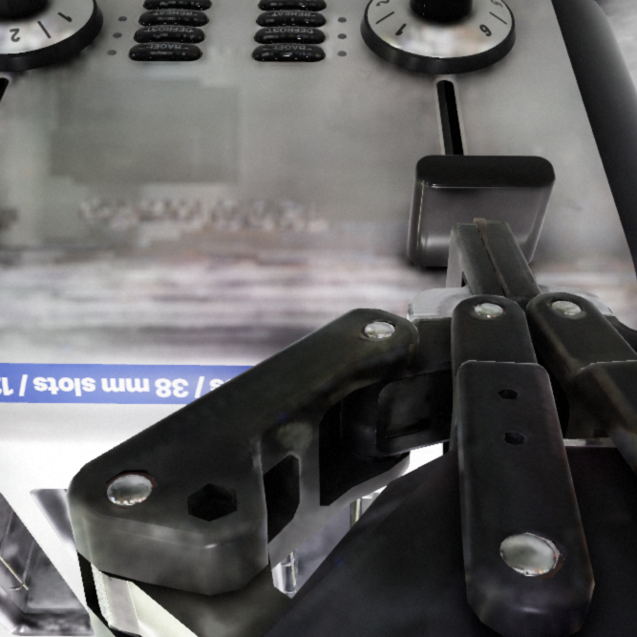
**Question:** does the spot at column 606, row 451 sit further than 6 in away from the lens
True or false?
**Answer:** False

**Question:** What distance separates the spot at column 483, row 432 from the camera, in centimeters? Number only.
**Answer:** 9.2

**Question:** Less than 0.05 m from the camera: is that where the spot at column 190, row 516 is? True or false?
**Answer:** False

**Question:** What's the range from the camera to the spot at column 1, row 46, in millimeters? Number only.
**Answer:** 247

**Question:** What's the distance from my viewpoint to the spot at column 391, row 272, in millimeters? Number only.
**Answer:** 195

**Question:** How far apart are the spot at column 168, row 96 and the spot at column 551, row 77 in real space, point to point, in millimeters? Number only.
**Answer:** 119

